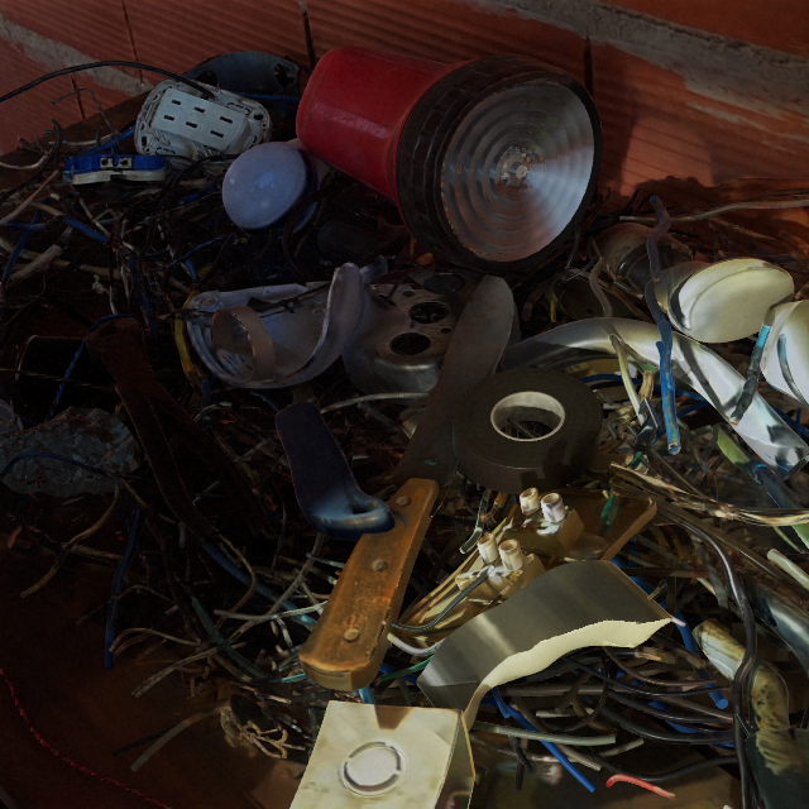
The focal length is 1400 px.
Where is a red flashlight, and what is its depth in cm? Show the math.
Position in the image: (475, 171)
Opposite edges: (414, 237), (479, 58)
Apparent size = √((479 − 414)² + (237 − 58)²) = 190 px
Actual size ≈ 10.5 cm
Depth = focal length × actual size ÷ apparent size = 1400 × 10.5 ÷ 190 = 77.4 cm
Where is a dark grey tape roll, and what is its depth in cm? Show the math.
Position in the image: (568, 396)
Opposite edges: (452, 431), (601, 431)
Apparent size = 601 − 452 = 149 px
Actual size ≈ 7.0 cm
Depth = focal length × actual size ÷ apparent size = 1400 × 7.0 ÷ 149 = 65.8 cm
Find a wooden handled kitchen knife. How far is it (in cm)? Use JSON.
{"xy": [360, 590], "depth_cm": 61.4}
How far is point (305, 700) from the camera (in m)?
0.626
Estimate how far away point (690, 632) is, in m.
0.619
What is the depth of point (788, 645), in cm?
59.6
